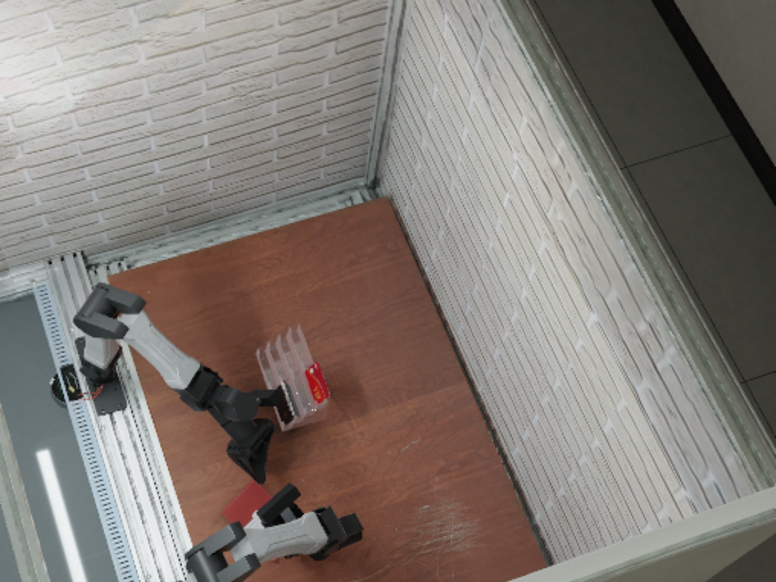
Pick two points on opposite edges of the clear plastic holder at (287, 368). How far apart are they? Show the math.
Physical size ≈ 20.5 cm
Endpoints: (277, 337), (307, 424)
Size in the image = √((307 - 277)² + (424 - 337)²) = 92 px
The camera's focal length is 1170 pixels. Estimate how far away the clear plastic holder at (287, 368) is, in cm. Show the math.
Depth = focal length · physical size / size in the image = 1170 · 20.5 / 92 = 260.7 cm
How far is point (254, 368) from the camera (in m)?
2.638
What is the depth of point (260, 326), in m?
2.681
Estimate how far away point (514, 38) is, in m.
1.796
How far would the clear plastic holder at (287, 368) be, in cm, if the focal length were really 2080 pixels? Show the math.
Depth = focal length · physical size / size in the image = 2080 · 20.5 / 92 = 463.5 cm
